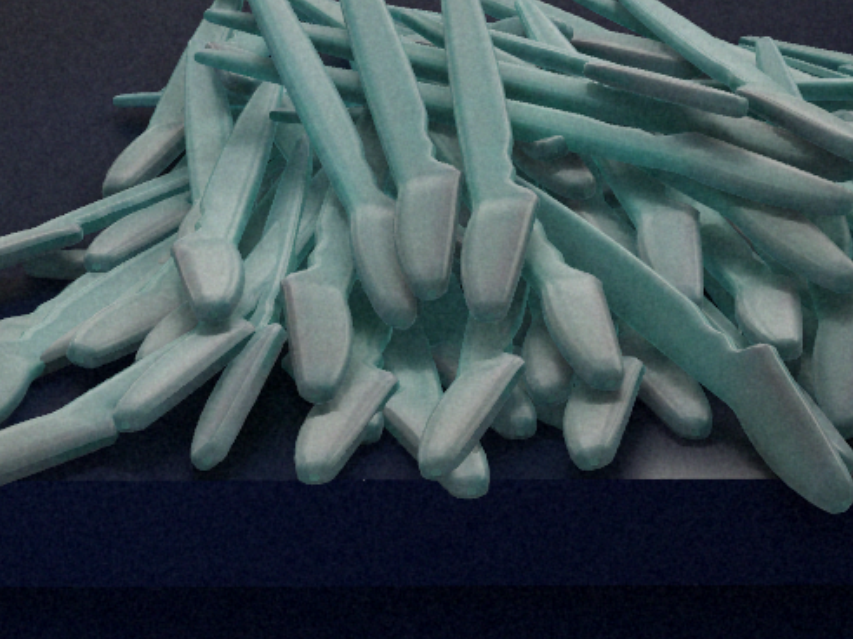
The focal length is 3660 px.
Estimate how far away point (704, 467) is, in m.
0.638
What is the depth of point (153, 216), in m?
0.746
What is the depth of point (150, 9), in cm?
93.0
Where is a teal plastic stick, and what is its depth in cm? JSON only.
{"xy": [330, 268], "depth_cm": 68.5}
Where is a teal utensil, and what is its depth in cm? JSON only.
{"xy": [763, 388], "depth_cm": 64.0}
